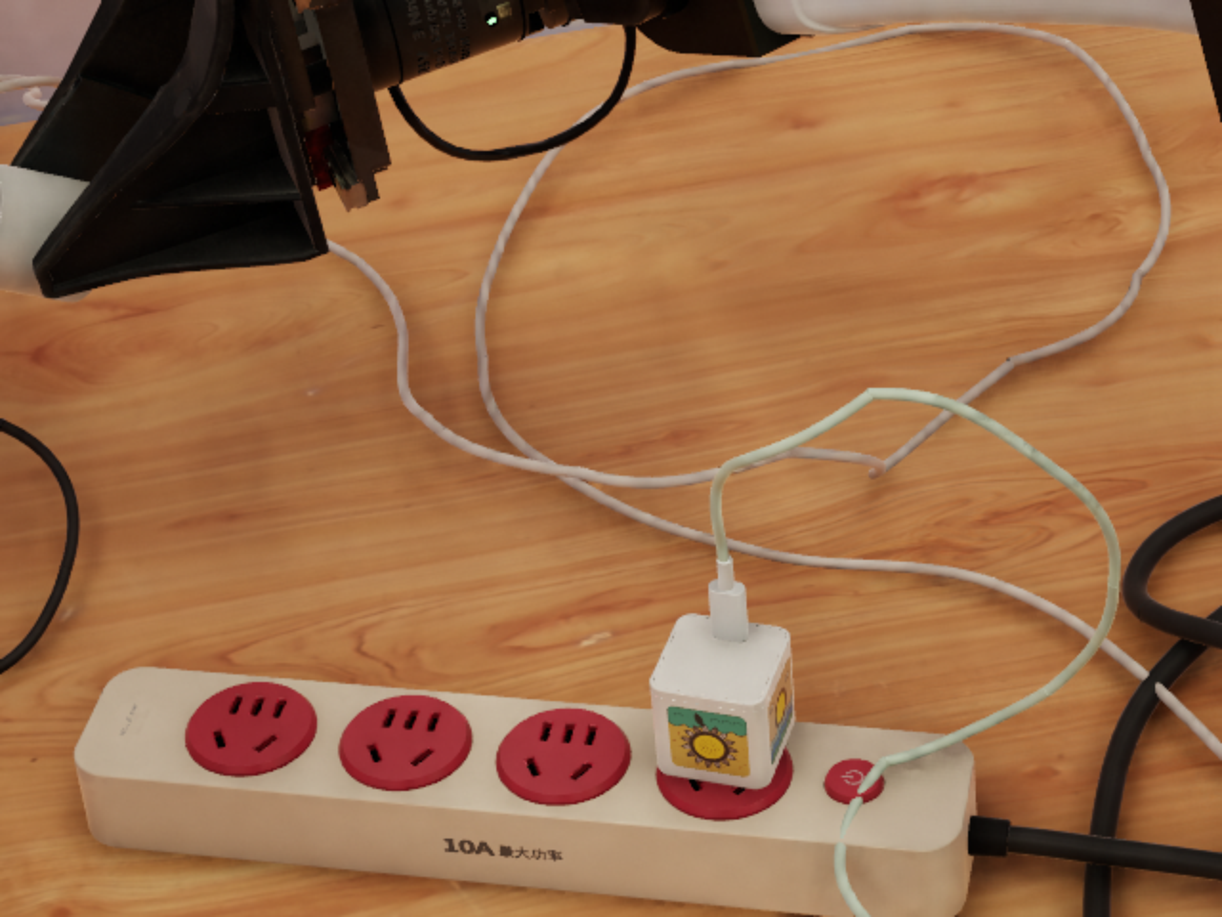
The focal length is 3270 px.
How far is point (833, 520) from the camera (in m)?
1.015
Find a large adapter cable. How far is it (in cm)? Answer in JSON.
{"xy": [18, 654], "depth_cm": 98.8}
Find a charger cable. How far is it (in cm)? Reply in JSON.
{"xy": [1066, 675], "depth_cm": 86.3}
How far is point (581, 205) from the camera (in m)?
1.166
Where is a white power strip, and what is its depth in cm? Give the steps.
Location: (478, 812)
Edges: (74, 756), (1007, 835)
Size in pixels = √((1007 − 74)² + (835 − 756)²) = 936 px
Real size ≈ 25.9 cm
Depth = focal length × real size ÷ size in pixels = 3270 × 25.9 ÷ 936 = 90.5 cm
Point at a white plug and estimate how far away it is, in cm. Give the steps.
Location: (745, 713)
Edges: (721, 561), (721, 785)
Size in pixels = 785 − 561 = 224 px
Real size ≈ 6.3 cm
Depth = focal length × real size ÷ size in pixels = 3270 × 6.3 ÷ 224 = 92.0 cm
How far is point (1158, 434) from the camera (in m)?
1.036
